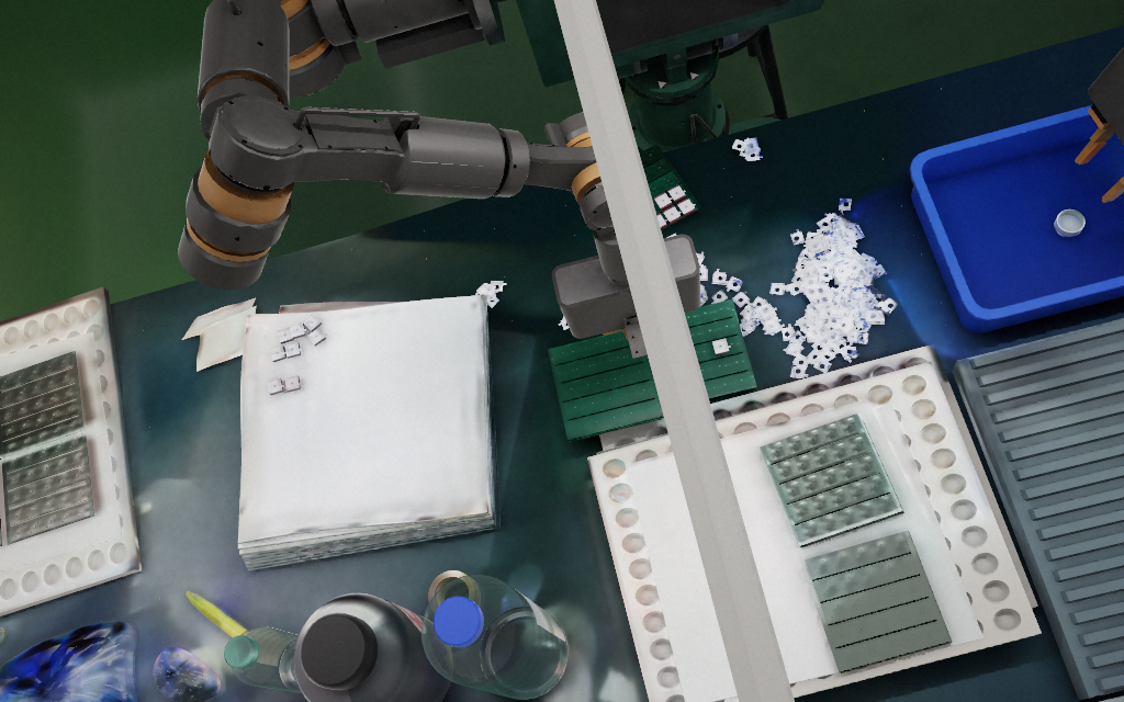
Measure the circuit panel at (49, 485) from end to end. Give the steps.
Real span ≈ 11.7 cm
Endpoints: (4, 501), (89, 472)
Span in the image = √((89 - 4)² + (501 - 472)²) = 90 px
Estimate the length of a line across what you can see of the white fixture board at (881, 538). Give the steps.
Real span ≈ 30.6 cm
Endpoints: (838, 387), (917, 665)
Span in the image = √((917 - 838)² + (665 - 387)²) = 289 px
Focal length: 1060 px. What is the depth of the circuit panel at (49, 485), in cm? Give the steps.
Depth = focal length × real span / span in the image = 1060 × 11.7 / 90 = 137.8 cm
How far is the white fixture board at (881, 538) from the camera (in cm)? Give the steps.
Depth = focal length × real span / span in the image = 1060 × 30.6 / 289 = 112.2 cm
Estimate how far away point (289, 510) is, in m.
1.225
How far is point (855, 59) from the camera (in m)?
2.262
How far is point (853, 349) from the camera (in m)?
1.244
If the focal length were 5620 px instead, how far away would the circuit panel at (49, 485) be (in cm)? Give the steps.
Depth = focal length × real span / span in the image = 5620 × 11.7 / 90 = 730.6 cm
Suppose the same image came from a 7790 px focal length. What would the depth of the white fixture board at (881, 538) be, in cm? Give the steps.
Depth = focal length × real span / span in the image = 7790 × 30.6 / 289 = 824.8 cm
